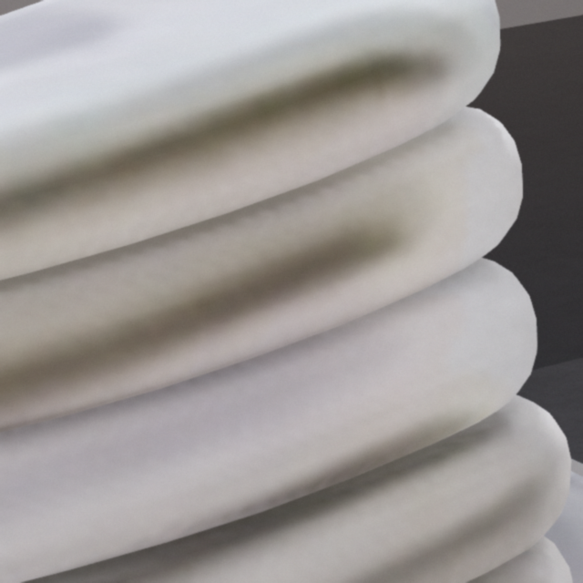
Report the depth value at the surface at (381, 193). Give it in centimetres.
50.0 centimeters.
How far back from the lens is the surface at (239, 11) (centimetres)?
52.2 centimeters.
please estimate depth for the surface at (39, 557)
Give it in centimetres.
46.8 centimeters.
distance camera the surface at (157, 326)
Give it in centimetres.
47.3 centimeters.
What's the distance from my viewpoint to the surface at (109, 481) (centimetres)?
47.1 centimeters.
